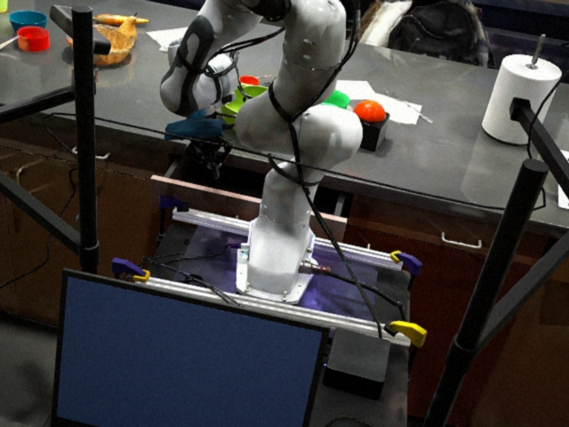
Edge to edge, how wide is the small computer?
0.4 feet

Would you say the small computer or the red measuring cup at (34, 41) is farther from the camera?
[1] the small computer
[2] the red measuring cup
2

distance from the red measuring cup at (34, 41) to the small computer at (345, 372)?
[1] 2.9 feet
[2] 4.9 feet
2

